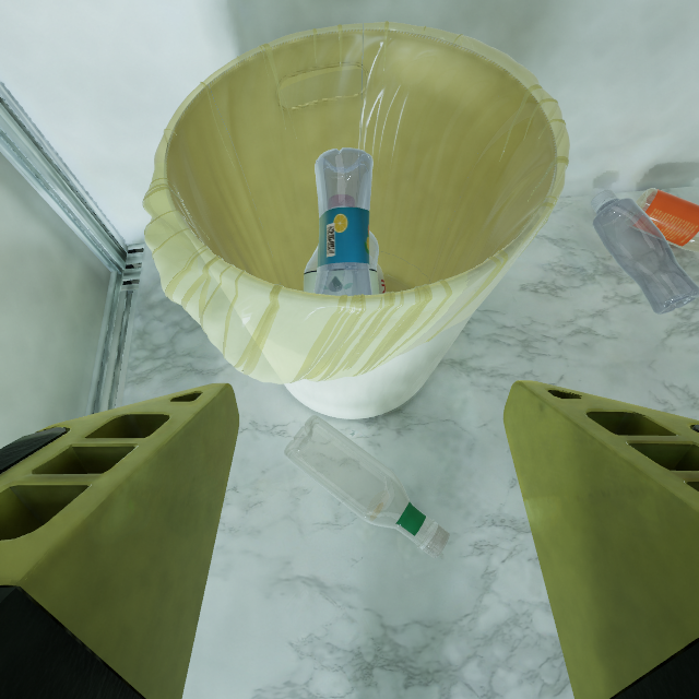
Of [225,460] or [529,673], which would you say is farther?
[529,673]

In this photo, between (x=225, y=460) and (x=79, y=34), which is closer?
(x=225, y=460)

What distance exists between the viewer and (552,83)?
0.468 meters

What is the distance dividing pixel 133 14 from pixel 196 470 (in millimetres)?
476

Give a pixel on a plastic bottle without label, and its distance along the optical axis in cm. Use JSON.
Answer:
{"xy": [670, 289], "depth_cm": 50.3}

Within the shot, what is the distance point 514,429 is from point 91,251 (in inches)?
26.60

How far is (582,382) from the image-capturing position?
50.1 centimetres

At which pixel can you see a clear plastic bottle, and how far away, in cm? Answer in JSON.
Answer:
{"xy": [383, 497], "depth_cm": 39.1}

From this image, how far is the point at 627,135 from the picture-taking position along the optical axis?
547mm

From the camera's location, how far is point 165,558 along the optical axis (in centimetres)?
6.5

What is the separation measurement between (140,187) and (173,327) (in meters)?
0.197

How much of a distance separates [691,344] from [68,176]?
846mm

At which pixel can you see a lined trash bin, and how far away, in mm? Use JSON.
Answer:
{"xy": [430, 84], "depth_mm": 330}

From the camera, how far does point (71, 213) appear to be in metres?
0.527

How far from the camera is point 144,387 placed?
0.500 m

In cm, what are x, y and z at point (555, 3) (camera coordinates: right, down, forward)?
(20.9, -35.0, 39.4)

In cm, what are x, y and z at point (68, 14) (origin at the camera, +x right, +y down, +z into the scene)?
(-26.0, -30.9, 35.9)

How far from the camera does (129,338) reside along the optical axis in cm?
55.0

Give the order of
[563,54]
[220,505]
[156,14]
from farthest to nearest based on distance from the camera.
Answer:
[563,54] > [156,14] > [220,505]

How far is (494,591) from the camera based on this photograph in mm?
404
